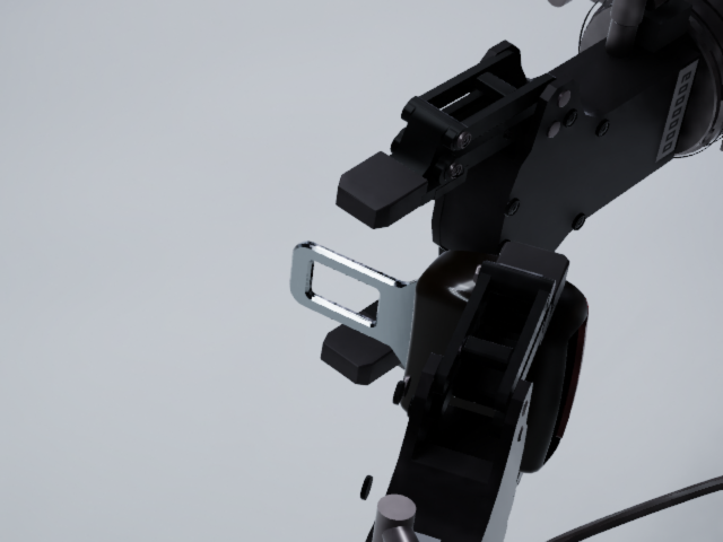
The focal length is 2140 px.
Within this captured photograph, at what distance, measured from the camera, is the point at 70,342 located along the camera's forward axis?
35.91 inches

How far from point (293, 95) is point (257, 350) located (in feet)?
0.714

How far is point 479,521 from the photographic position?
49.9 centimetres

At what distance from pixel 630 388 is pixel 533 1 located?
34.5 centimetres

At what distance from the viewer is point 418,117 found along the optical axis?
58.7 cm

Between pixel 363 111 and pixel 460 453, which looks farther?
pixel 363 111

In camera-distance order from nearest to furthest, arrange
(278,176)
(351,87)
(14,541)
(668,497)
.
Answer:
(668,497) → (14,541) → (278,176) → (351,87)

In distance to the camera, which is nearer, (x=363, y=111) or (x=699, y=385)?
(x=699, y=385)

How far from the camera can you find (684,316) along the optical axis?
2.921ft

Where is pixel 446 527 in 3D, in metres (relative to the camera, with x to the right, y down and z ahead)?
(0.020, 0.060, 0.497)

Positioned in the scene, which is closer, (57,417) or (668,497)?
(668,497)

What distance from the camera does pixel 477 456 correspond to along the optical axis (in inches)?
20.32

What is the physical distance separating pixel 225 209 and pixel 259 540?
23.6cm

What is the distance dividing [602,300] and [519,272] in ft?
1.237

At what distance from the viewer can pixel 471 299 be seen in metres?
0.525

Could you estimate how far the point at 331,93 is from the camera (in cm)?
107.5

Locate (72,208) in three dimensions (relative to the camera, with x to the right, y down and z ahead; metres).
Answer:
(-0.135, -0.029, 1.003)

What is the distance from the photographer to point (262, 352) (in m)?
0.894

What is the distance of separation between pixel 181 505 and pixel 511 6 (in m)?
0.422

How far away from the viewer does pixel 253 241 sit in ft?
3.171

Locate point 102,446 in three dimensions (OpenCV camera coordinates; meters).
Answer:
(-0.103, 0.070, 0.850)

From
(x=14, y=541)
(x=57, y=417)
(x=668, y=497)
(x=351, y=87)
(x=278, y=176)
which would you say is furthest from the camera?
(x=351, y=87)

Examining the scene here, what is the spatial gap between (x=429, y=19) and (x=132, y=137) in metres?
0.181
